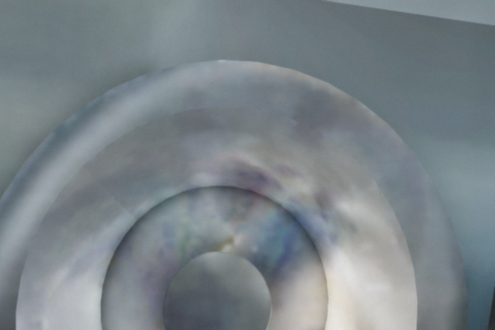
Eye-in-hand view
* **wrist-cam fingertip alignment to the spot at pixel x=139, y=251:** 10 millimeters left, then 3 millimeters up
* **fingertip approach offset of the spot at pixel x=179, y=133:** 8 millimeters
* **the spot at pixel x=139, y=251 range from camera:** 104 millimeters
